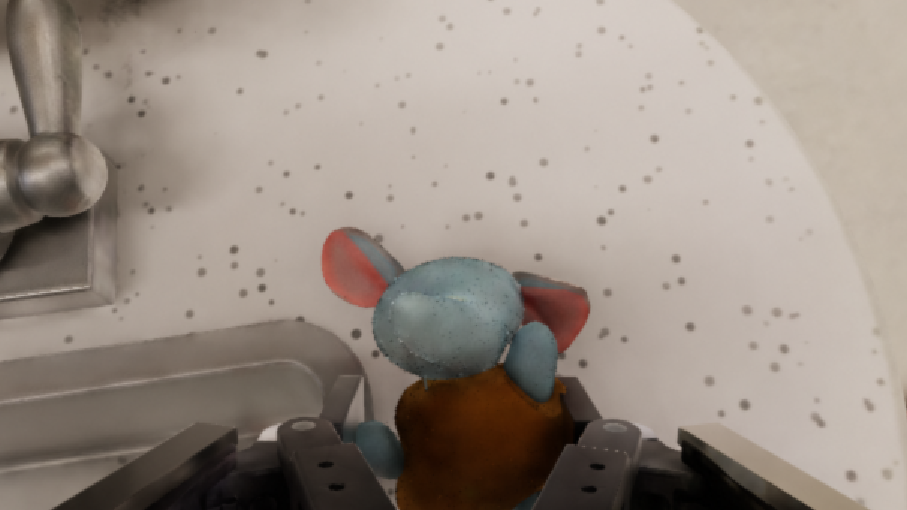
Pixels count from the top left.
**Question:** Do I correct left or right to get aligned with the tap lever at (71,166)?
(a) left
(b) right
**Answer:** a

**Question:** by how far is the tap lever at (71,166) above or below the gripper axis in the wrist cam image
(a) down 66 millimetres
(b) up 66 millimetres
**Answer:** b

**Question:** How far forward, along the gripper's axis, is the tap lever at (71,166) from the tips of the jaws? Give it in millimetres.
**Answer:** 17 millimetres

